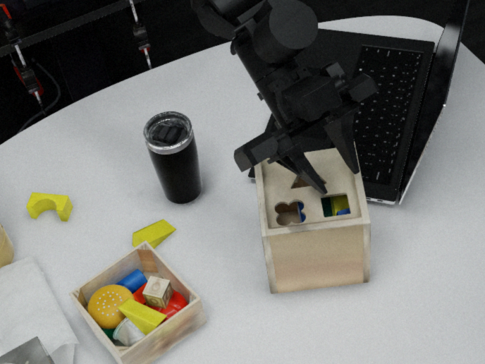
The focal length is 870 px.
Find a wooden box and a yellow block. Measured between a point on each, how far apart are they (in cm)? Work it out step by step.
Wooden box: pixel (153, 264), depth ≈ 124.1 cm
Yellow block: pixel (34, 205), depth ≈ 133.5 cm
Offset across the image ≈ 20.7 cm
Depth offset = 133.5 − 124.1 = 9.4 cm
Total distance = √(offset across the image² + depth offset²) = √(20.7² + 9.4²) = 22.7 cm
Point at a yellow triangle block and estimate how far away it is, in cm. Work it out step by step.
Position in the image: (146, 233)
Edge pixels: (132, 245), (173, 226)
Size in the image = √((173 − 132)² + (245 − 226)²) = 45 px
Actual size ≈ 6.7 cm
Distance from the camera = focal length × actual size ÷ size in the image = 870 × 6.7 ÷ 45 = 129.5 cm
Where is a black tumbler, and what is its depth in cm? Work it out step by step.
Position in the image: (185, 172)
Edge pixels: (156, 174), (199, 163)
Size in the image = √((199 − 156)² + (174 − 163)²) = 44 px
Actual size ≈ 6.5 cm
Distance from the camera = focal length × actual size ÷ size in the image = 870 × 6.5 ÷ 44 = 128.5 cm
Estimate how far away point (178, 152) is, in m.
1.230
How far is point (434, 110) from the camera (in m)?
1.173
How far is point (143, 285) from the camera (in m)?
1.214
